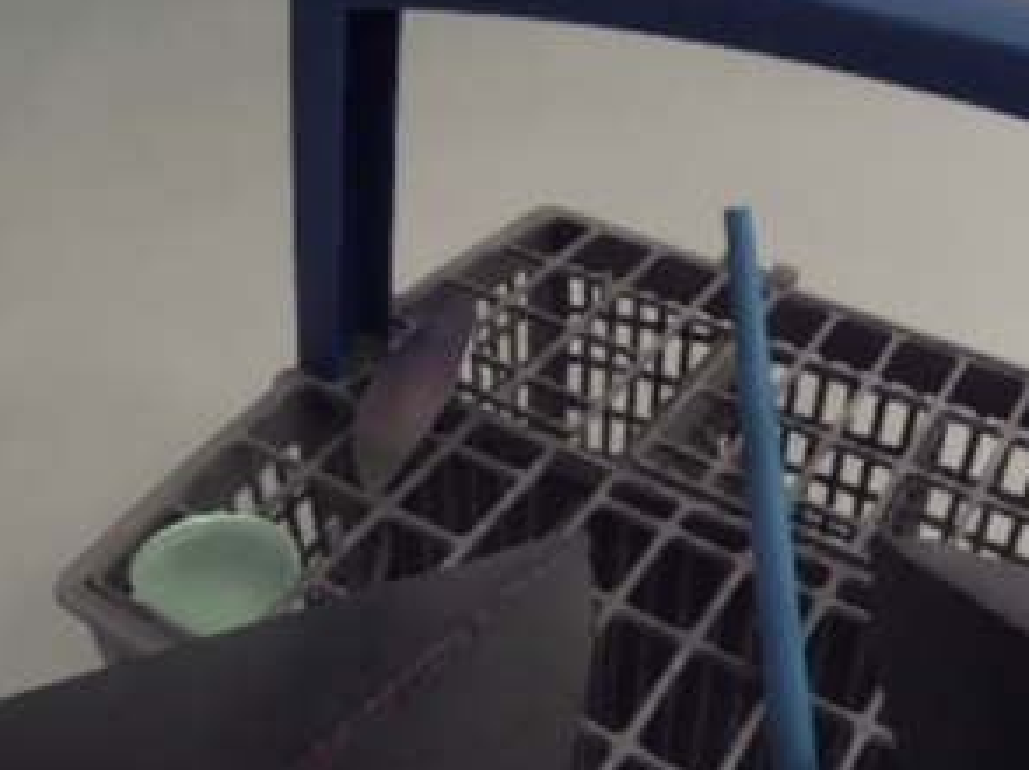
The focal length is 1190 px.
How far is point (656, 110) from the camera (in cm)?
61.2
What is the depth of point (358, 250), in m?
0.237
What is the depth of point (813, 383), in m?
0.435
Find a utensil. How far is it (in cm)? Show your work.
Location: (397, 390)
Opposite edges: (357, 469), (465, 307)
Size in the image = sqrt((465 - 357)^2 + (469 - 307)^2) = 195 px
Actual size: about 3.4 cm
Depth = focal length * actual size / size in the image = 1190 * 3.4 / 195 = 20.7 cm
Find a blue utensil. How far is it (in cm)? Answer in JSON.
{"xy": [754, 372], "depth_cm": 16.0}
